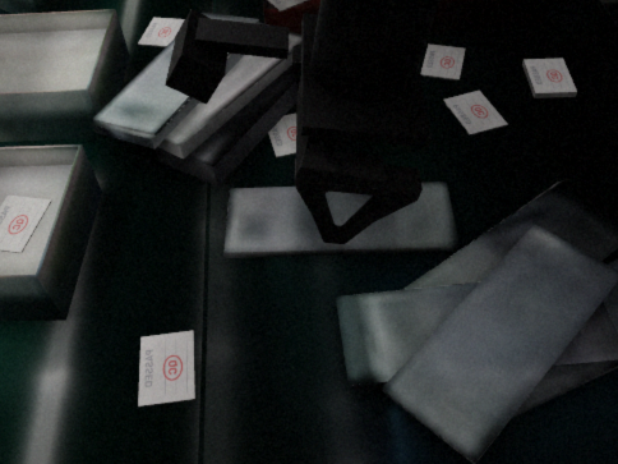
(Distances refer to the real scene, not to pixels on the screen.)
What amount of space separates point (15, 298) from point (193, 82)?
176 mm

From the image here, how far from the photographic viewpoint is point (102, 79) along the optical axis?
0.49m

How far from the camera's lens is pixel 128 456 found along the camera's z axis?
331mm

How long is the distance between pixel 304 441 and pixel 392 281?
0.393 ft

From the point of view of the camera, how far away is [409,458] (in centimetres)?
32.7

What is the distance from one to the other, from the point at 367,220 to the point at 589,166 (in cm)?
20.2

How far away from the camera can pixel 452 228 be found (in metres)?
0.42

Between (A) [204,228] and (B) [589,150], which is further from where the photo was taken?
(B) [589,150]

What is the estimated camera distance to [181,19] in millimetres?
605

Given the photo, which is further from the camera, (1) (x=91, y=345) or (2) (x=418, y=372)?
(1) (x=91, y=345)

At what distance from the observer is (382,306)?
0.37 meters

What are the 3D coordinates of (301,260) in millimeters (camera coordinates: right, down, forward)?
(-5, 19, 413)

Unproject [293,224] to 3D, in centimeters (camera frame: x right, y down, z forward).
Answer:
(-1.1, -0.5, 42.6)

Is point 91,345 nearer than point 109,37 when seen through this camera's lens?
Yes

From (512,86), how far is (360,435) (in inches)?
13.03

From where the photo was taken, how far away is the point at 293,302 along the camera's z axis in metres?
0.39

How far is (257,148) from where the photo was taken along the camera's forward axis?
484 millimetres
